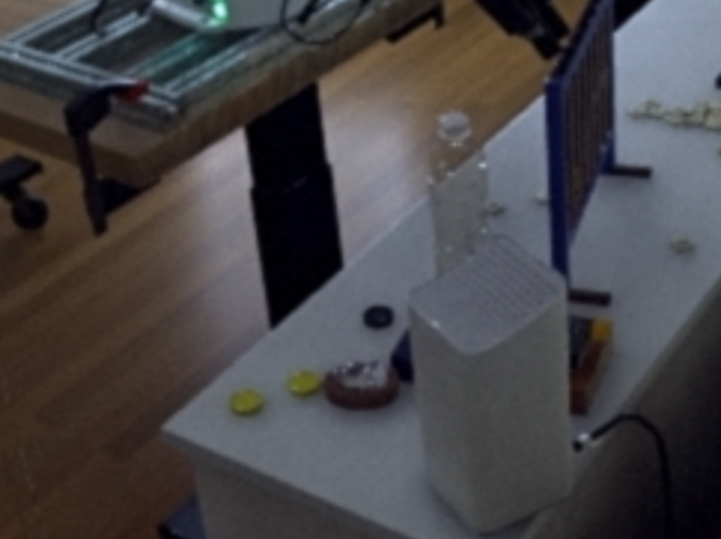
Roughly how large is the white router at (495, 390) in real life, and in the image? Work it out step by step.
Actual span: about 23.1 cm
Edges: (480, 244), (510, 526)
Span in the image = sqrt((510 - 480)^2 + (526 - 244)^2) = 284 px
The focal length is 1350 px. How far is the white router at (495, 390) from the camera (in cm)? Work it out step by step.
Depth = focal length * actual span / span in the image = 1350 * 23.1 / 284 = 109.8 cm
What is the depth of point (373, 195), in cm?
289.0
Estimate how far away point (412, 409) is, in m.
1.254
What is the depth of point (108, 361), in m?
2.454
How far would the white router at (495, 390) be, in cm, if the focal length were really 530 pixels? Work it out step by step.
Depth = focal length * actual span / span in the image = 530 * 23.1 / 284 = 43.1 cm
